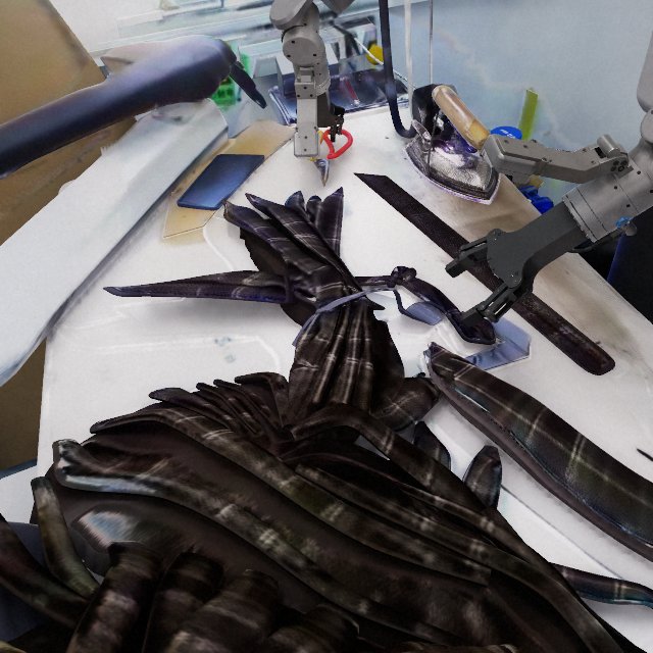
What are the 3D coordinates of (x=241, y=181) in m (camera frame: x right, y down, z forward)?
(-0.154, -0.264, 1.144)

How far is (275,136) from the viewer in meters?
1.268

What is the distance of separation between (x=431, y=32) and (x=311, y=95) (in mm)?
317

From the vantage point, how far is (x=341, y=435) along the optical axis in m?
0.654

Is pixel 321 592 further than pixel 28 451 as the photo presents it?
No

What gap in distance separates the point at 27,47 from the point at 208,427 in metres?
0.951

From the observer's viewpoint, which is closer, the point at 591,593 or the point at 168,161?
the point at 591,593

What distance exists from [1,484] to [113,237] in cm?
41.7

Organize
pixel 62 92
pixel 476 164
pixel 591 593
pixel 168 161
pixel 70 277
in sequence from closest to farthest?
pixel 591 593, pixel 70 277, pixel 476 164, pixel 168 161, pixel 62 92

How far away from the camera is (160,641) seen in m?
0.363

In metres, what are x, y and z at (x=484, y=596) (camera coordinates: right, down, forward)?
(0.128, 0.218, 0.511)

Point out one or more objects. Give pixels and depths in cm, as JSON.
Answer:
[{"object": "clothes iron", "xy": [455, 141], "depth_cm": 112.0}, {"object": "plaid strip", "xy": [631, 509], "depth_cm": 61.5}]

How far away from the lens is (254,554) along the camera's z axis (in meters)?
0.533

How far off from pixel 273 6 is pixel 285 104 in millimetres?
477

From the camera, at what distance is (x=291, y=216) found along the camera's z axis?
100.6 centimetres

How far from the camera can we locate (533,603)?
51.7 centimetres

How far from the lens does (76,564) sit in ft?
1.497

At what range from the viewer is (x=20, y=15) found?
1.168m
